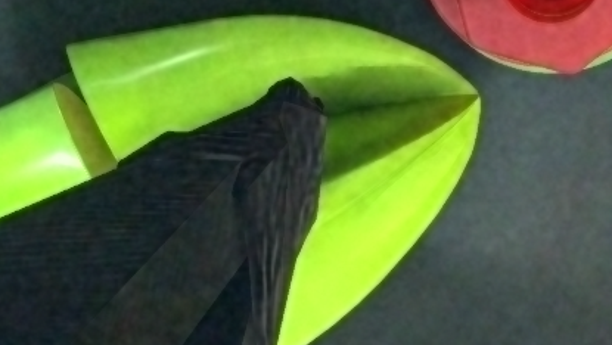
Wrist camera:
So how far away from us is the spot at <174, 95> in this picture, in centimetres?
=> About 17.7 cm
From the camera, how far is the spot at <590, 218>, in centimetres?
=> About 21.2 cm
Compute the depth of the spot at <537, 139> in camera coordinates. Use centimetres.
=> About 20.7 cm
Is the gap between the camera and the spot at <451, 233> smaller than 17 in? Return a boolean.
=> True
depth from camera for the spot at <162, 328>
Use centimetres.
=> About 10.5 cm
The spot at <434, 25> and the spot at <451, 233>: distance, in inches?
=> About 1.4 in
